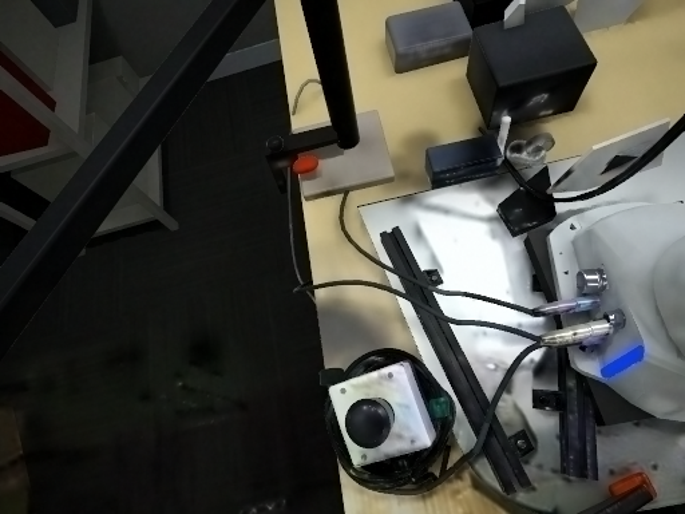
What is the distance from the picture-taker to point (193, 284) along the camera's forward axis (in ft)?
5.01

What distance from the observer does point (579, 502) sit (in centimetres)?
39.1

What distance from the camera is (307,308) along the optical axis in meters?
1.43

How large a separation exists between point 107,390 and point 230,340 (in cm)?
45.8

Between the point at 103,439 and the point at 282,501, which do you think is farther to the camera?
the point at 103,439

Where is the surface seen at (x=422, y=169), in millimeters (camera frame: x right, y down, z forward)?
(110, -121, 563)

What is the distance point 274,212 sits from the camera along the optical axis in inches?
63.16

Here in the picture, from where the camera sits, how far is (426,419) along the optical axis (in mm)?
368

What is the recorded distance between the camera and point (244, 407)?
1320mm

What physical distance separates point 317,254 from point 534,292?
267 millimetres

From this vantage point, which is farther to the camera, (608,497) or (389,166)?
(389,166)

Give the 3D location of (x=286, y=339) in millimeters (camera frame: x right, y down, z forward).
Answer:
(-190, 282, 1391)

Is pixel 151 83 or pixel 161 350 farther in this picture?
pixel 161 350

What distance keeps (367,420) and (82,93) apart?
55.32 inches

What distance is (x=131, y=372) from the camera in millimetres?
1423

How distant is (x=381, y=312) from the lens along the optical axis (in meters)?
0.50

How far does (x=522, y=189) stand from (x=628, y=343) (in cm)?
22.3
